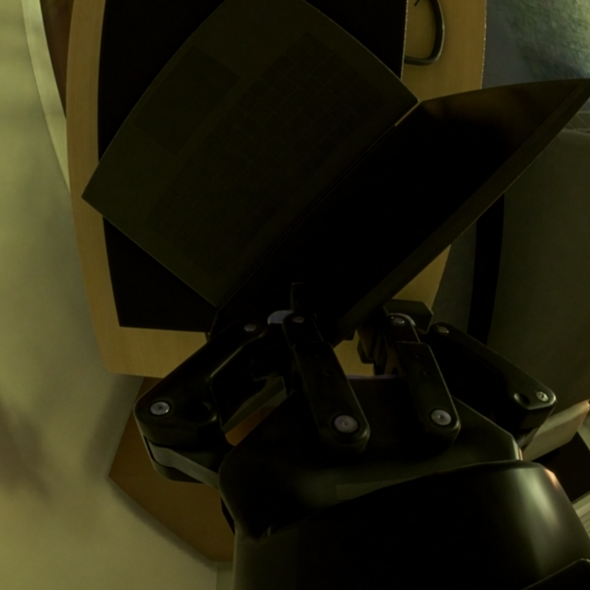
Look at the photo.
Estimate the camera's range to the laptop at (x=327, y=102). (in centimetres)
29.3
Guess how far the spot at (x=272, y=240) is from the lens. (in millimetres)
356
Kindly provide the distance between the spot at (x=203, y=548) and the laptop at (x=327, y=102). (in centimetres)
190.5
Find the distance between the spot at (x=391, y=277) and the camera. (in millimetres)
131
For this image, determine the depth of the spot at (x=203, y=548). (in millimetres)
1300
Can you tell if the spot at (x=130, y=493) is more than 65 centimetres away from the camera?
yes
